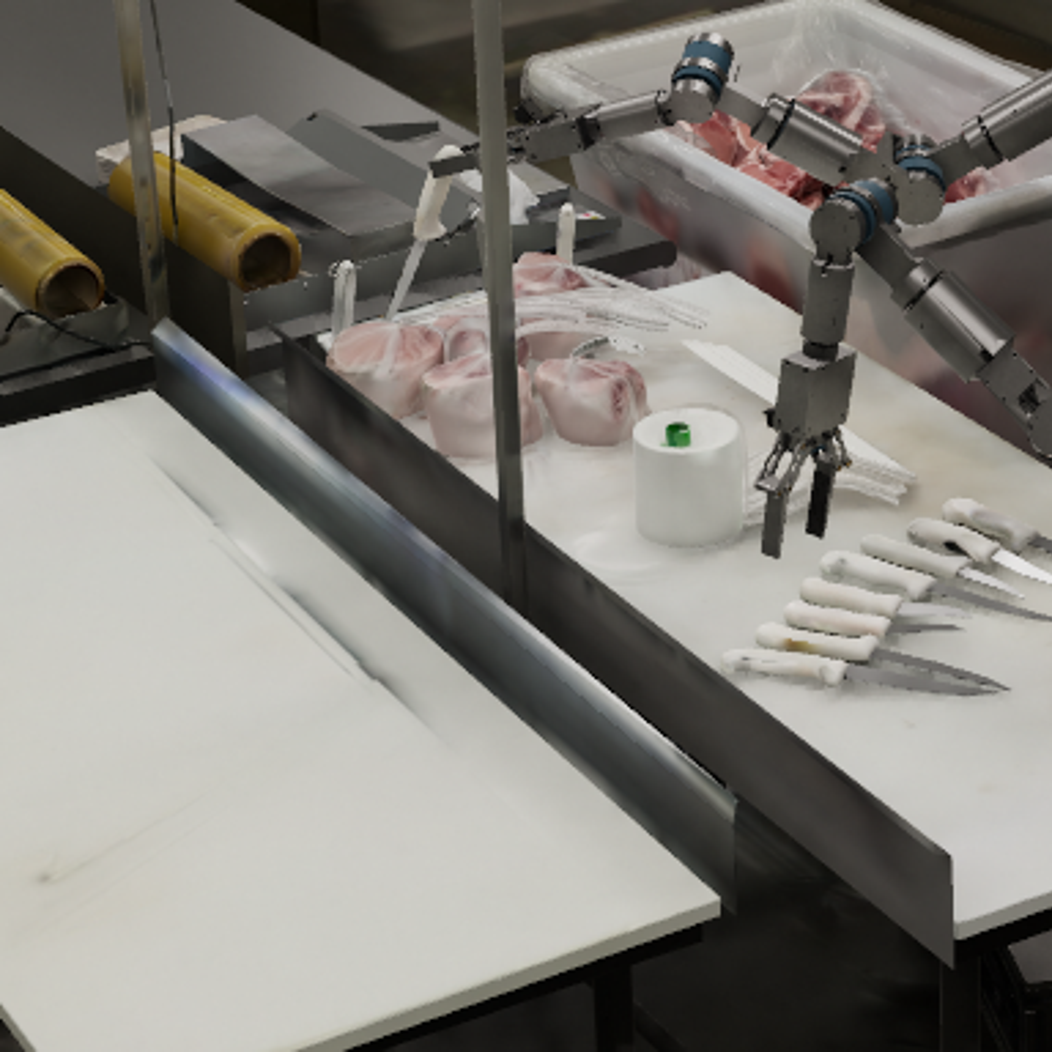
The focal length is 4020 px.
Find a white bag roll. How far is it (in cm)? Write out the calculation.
Location: (691, 458)
Opposite edges: (633, 475), (747, 475)
Size in pixels = 747 − 633 = 114 px
True size ≈ 13.1 cm
Distance from the camera = focal length × true size ÷ size in pixels = 4020 × 13.1 ÷ 114 = 461.9 cm
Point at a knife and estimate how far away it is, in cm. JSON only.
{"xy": [842, 620], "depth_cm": 434.6}
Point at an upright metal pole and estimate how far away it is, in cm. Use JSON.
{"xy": [494, 247], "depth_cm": 426.9}
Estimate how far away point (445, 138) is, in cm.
571.7
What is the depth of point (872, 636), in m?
4.309
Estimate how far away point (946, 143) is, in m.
4.923
